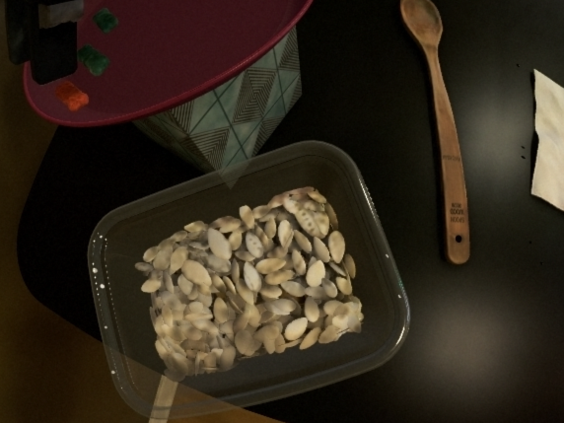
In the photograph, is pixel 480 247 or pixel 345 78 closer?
pixel 480 247

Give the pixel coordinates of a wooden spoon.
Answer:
[456, 222]

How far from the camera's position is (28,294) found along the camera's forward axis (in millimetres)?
307

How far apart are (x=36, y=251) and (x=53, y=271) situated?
0.120 ft

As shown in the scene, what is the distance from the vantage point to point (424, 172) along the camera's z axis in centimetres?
25.0

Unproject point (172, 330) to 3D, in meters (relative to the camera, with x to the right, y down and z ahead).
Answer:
(-0.076, 0.083, 0.200)

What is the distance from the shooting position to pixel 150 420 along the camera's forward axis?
0.76 meters

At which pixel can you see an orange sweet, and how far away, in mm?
[66, 89], 138 mm

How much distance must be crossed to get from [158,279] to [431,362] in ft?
0.71

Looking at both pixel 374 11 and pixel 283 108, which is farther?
pixel 374 11

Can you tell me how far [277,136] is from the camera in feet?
0.89

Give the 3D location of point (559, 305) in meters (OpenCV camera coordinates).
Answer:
(0.257, 0.085, 0.206)

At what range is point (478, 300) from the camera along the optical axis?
8.59 inches

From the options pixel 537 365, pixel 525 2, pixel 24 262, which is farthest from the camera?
pixel 525 2

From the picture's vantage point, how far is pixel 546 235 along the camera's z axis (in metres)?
0.22

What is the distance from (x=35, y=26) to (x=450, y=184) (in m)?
0.28

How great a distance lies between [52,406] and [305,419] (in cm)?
45.7

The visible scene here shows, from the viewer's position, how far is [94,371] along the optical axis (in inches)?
18.66

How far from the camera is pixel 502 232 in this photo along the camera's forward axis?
23.0 centimetres
